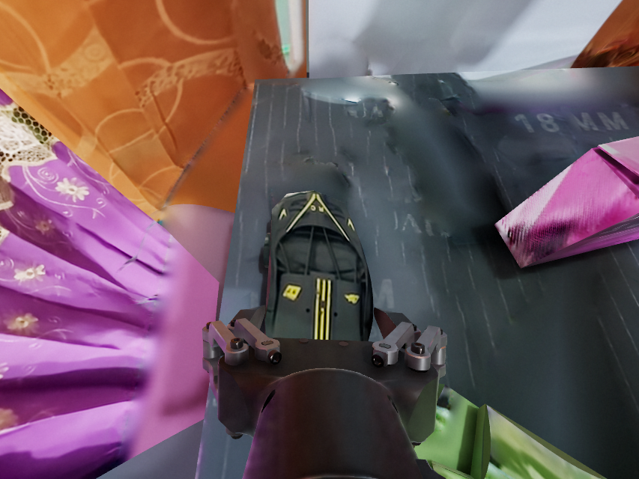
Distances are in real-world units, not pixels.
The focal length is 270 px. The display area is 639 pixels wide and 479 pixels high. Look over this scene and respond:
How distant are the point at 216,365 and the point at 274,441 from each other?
0.092 metres

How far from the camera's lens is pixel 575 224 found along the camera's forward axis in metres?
0.222

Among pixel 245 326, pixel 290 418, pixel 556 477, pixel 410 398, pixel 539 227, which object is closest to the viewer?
pixel 290 418

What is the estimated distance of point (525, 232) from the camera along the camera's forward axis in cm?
26.7

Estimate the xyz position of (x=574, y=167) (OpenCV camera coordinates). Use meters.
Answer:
(0.189, -0.054, 0.214)

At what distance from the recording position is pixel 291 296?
20.8cm

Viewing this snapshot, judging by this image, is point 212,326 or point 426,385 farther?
point 212,326

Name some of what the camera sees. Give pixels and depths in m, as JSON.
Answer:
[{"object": "pink cardboard box", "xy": [624, 201], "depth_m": 0.190}]

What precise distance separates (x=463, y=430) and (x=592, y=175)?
20.0 cm

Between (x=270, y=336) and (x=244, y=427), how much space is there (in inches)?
4.14

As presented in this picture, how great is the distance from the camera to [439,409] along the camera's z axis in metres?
0.195

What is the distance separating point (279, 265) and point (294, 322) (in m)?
0.050

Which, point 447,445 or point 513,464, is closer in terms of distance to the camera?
point 513,464

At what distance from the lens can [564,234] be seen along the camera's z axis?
0.762 ft

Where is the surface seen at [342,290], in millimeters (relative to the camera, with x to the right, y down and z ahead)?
(17, 39, 208)

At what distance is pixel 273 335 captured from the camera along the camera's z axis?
0.203 metres

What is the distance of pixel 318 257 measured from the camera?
22.5cm

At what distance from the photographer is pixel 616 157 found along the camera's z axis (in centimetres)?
18.9
